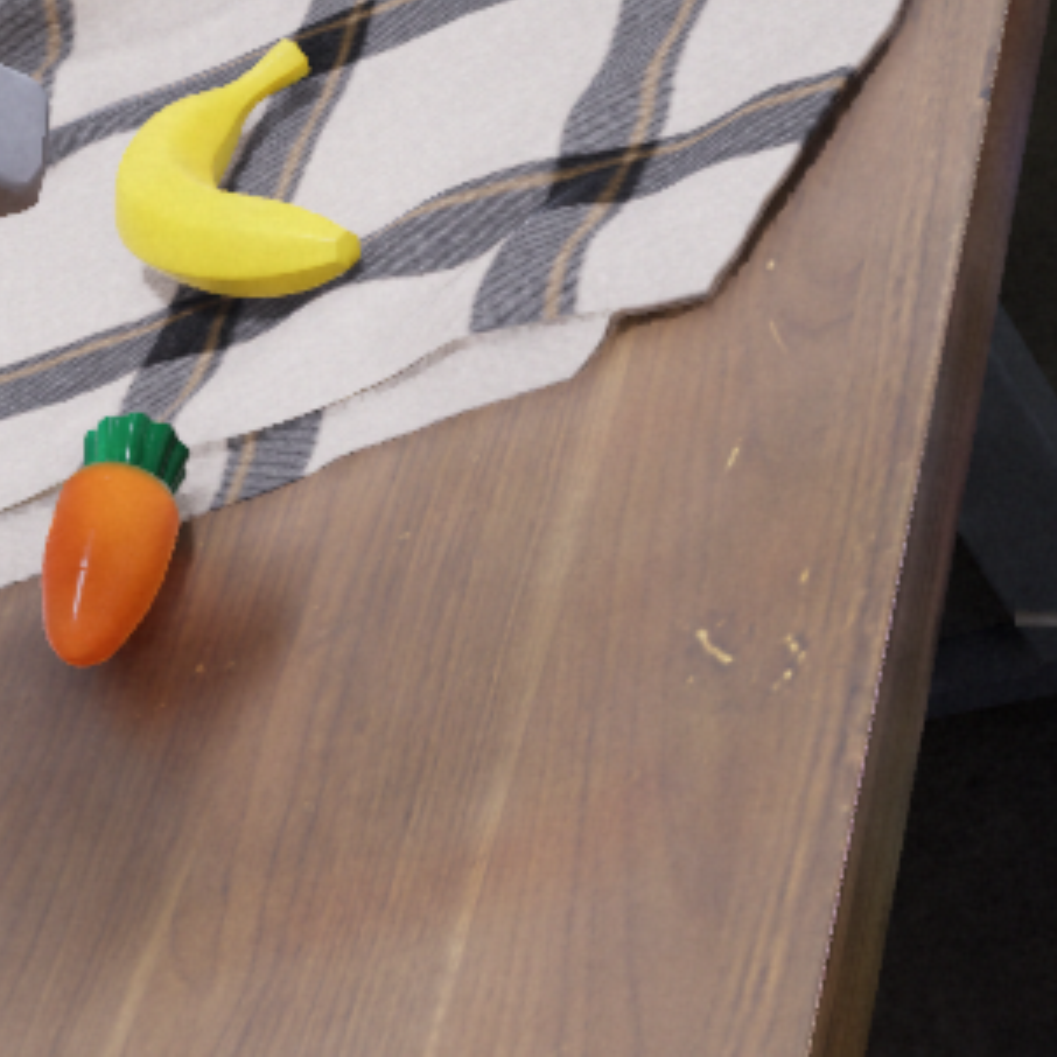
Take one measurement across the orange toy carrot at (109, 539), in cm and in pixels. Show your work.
Physical span ≈ 3.8 cm
Opposite edges: (53, 521), (169, 559)
Span in pixels = √((169 - 53)² + (559 - 521)²) = 122 px
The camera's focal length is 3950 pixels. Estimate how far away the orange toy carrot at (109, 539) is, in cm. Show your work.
Depth = focal length × physical span / span in pixels = 3950 × 3.8 / 122 = 123.0 cm
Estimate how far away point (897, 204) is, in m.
1.172
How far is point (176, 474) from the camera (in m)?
1.255
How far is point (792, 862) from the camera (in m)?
0.961
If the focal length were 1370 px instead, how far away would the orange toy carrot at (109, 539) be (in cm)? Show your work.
Depth = focal length × physical span / span in pixels = 1370 × 3.8 / 122 = 42.7 cm
